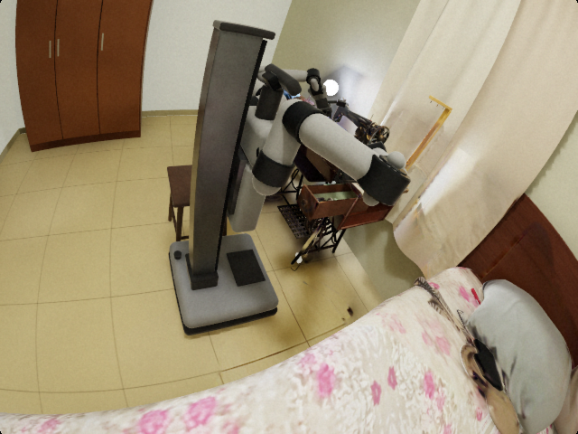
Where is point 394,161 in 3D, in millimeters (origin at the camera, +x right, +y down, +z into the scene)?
(186, -98, 404)

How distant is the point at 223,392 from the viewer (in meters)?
0.42

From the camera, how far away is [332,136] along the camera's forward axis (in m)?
0.45

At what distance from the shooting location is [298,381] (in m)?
0.46

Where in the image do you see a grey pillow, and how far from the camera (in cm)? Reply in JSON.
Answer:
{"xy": [511, 318], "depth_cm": 59.8}

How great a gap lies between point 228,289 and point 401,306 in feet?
2.50

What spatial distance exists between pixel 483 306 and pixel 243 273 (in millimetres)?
1087

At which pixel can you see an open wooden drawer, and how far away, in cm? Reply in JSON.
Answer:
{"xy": [327, 210], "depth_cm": 98.9}

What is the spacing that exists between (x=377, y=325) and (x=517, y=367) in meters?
0.61

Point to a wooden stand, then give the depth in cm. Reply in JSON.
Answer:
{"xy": [435, 129], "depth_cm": 96.8}

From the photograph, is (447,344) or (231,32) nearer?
(231,32)

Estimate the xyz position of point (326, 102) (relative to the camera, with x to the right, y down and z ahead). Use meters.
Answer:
(0.173, -0.527, 1.053)

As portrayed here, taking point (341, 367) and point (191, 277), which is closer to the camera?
point (341, 367)

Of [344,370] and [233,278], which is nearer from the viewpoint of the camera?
[344,370]

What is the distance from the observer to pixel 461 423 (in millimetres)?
415

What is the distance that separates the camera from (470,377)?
1.766 ft

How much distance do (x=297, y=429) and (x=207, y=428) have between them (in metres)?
0.18

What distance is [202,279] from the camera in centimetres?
101.1

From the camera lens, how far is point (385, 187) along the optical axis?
15.81 inches

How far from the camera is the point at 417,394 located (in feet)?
1.57
